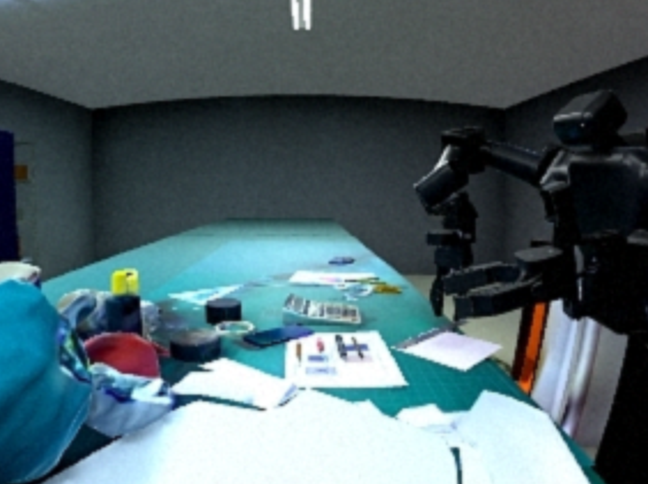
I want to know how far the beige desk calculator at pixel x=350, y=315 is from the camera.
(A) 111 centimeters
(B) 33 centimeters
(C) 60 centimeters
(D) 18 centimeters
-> A
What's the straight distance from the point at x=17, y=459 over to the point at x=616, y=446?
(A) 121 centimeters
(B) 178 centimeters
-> A
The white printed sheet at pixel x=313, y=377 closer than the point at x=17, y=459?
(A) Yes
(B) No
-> B
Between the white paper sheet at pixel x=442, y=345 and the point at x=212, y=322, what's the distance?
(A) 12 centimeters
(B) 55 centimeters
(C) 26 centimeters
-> B
